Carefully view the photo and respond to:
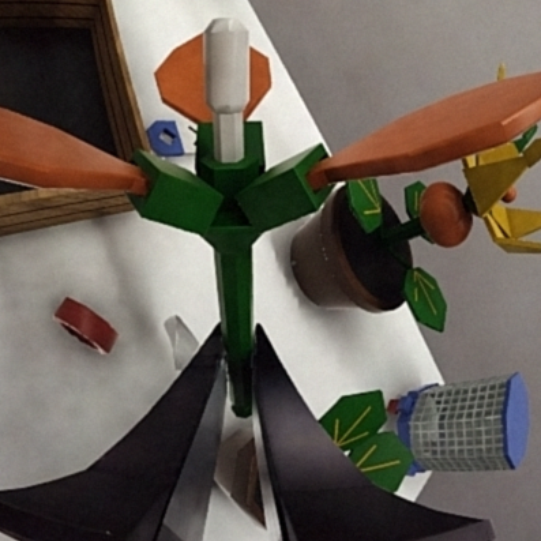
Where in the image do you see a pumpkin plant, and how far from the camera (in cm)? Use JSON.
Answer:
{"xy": [326, 267], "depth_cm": 19.7}

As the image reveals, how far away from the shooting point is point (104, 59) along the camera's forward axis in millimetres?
157

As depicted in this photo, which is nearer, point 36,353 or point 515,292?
point 36,353

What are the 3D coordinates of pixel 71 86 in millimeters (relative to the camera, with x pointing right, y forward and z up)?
(-114, 155, 100)

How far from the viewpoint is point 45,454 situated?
0.12 meters

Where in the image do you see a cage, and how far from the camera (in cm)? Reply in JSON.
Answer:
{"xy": [474, 427], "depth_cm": 19.1}

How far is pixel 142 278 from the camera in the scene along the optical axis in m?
0.17

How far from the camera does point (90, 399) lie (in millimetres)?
135

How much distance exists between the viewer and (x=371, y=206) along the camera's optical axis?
0.18 meters

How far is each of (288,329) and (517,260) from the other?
1.582ft

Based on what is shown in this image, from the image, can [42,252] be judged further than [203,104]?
Yes

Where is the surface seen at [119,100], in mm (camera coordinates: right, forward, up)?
(-79, 151, 85)

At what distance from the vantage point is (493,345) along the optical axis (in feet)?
1.81

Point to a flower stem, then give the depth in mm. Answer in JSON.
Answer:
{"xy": [224, 173], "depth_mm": 59}

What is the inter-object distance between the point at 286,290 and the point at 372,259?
58mm

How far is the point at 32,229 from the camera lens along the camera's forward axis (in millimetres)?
133

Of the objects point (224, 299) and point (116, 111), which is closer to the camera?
point (224, 299)

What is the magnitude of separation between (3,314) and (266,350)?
11.6cm

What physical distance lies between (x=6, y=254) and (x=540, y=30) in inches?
26.09

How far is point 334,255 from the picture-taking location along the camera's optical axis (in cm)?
18.6
